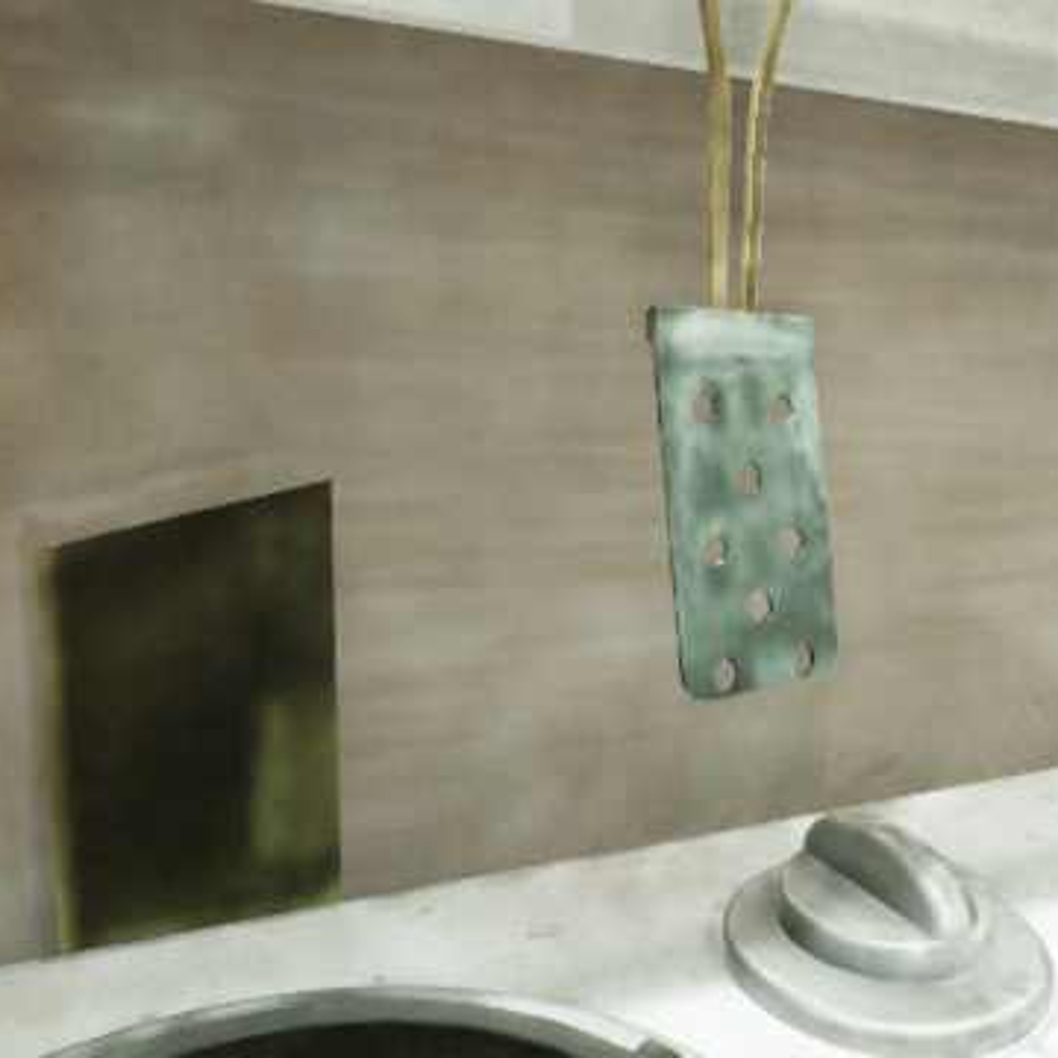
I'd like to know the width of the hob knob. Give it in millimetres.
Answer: 23 mm
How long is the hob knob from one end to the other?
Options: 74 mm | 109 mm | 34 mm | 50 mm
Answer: 34 mm
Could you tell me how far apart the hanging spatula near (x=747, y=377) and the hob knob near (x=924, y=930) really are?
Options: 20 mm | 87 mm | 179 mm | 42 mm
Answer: 87 mm
